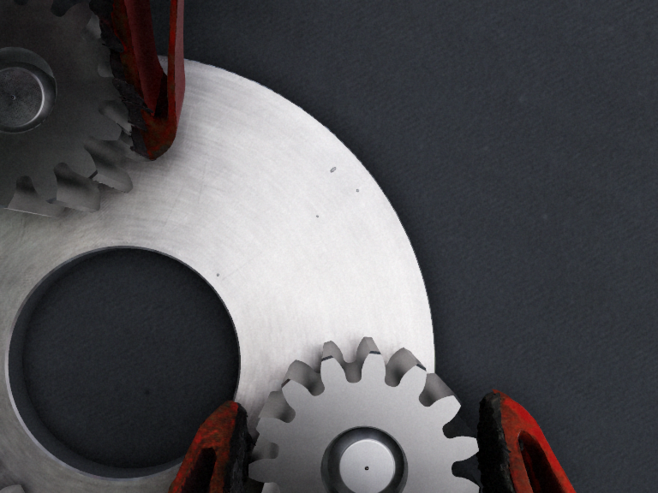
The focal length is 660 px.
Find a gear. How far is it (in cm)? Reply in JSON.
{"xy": [368, 395], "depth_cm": 11.9}
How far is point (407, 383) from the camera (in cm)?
11.9
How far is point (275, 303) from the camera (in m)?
0.146
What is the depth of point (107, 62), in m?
0.121
